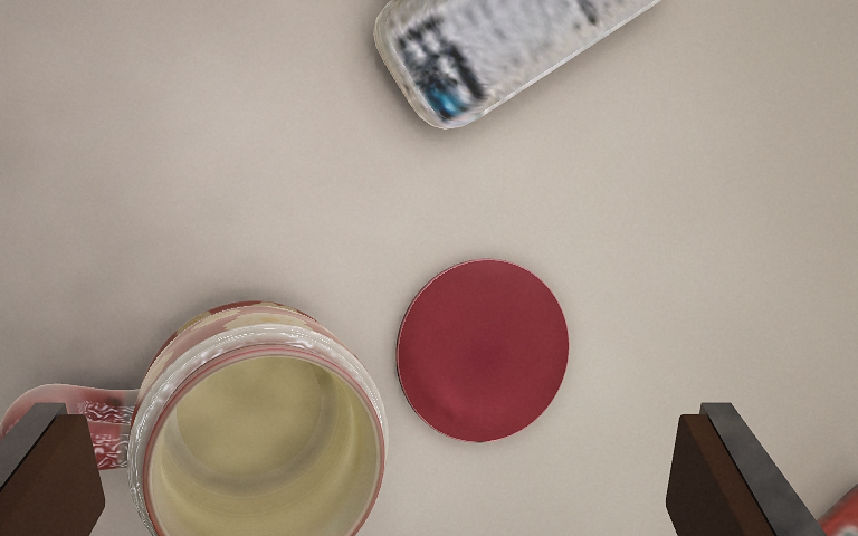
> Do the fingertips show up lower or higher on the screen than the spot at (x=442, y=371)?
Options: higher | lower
lower
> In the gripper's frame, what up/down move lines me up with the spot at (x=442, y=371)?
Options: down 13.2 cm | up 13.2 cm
down 13.2 cm
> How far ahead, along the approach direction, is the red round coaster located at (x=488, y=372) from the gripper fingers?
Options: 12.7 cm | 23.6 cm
23.6 cm
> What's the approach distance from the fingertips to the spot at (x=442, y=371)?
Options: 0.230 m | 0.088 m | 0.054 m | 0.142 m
0.230 m
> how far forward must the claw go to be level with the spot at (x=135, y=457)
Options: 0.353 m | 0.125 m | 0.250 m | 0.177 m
0.125 m
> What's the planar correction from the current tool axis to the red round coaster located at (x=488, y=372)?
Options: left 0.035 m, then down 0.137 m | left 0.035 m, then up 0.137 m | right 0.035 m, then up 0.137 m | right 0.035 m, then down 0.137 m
right 0.035 m, then down 0.137 m
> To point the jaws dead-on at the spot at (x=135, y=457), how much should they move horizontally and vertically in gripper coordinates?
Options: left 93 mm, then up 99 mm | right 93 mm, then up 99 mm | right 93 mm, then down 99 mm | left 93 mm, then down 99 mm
left 93 mm, then down 99 mm
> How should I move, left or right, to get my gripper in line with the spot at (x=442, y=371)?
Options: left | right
right
